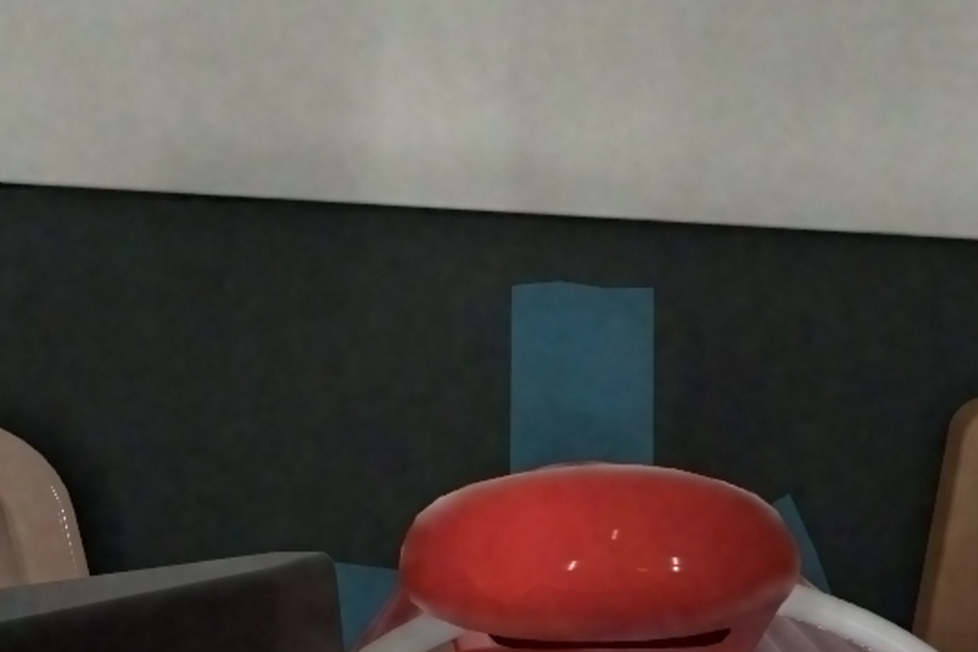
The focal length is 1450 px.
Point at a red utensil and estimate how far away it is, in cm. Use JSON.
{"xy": [594, 585], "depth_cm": 7.5}
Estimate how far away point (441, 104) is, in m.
0.231
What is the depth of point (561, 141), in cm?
23.5
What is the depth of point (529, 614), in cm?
7.7
